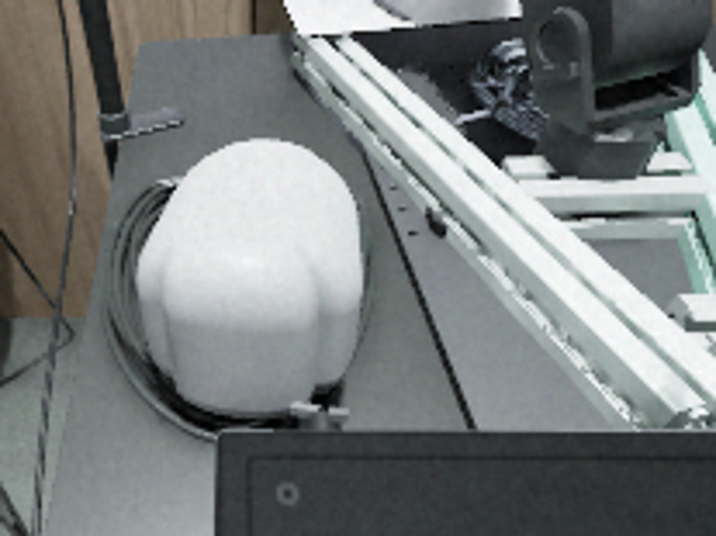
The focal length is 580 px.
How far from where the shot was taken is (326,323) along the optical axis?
25.7cm

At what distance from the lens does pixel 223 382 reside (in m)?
0.252

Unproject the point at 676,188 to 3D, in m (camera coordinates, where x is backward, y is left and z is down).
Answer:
(-0.410, -0.172, -0.051)

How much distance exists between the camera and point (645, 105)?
0.390 metres

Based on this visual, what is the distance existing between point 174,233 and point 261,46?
0.452 meters

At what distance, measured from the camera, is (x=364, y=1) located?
582 millimetres

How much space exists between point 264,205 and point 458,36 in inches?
19.37

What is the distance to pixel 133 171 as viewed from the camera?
1.448ft

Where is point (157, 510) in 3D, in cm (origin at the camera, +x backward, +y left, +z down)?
(-26.5, 10.0, 11.4)

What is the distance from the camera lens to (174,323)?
23.3cm

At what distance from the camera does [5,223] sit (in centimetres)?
117.9

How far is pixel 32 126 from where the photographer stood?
3.351 ft
